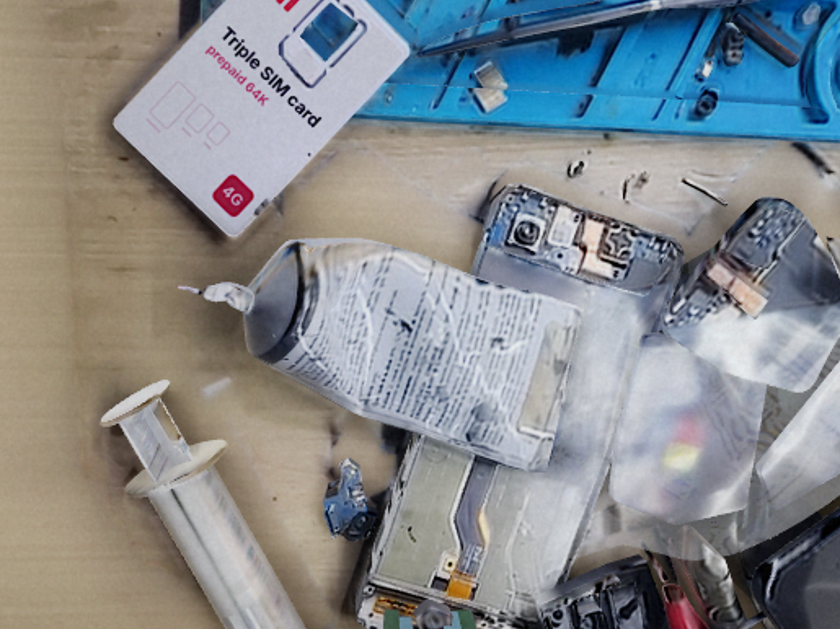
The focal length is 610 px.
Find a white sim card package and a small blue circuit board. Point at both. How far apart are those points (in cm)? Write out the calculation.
White sim card package: at (224, 142), depth ≈ 20.2 cm
Small blue circuit board: at (346, 514), depth ≈ 21.8 cm
Gap in the image plane ≈ 13.6 cm
Depth gap = 21.8 - 20.2 = 1.6 cm
Total distance = √(gap in the image plane² + depth gap²) = √(13.6² + 1.6²) = 13.7 cm
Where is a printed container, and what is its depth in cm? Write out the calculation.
Pixel: (503, 354)
Edge pixels: (225, 282), (562, 392)
Span in the image = √((562 - 225)² + (392 - 282)²) = 354 px
True span ≈ 11.8 cm
Distance = focal length × true span / span in the image = 610 × 11.8 / 354 = 20.3 cm
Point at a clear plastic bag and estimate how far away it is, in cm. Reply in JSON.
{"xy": [780, 453], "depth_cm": 19.6}
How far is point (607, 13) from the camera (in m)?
0.204
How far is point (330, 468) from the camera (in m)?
0.222
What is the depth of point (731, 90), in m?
0.216
